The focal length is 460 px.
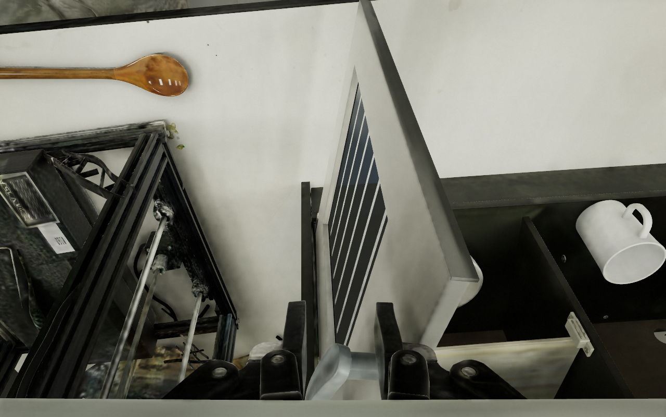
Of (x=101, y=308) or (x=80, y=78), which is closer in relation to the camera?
(x=101, y=308)

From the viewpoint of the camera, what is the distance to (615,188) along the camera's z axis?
2.019ft

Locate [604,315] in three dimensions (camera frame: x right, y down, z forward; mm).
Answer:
(445, 175, 751)

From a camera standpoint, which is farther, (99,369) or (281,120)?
(99,369)

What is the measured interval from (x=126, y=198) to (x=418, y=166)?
0.34 m

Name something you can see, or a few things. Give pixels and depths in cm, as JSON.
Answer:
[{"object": "brown spoon", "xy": [173, 81], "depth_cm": 53.0}, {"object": "white mug", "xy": [623, 261], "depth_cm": 58.7}]

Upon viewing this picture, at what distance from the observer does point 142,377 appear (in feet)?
2.68

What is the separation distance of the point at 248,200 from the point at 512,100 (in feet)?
1.24

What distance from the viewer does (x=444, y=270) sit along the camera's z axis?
0.533 feet

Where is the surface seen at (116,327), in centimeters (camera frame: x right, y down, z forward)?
(-33.4, 18.4, 70.6)

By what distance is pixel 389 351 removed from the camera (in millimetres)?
159

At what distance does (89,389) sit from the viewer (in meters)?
0.81

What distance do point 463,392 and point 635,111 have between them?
0.61 meters

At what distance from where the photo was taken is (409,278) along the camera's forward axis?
20.0 centimetres

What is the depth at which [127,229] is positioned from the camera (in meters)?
0.44

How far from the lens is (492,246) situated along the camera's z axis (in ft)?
2.08

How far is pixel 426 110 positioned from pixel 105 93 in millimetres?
391

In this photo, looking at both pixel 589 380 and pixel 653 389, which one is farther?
pixel 653 389
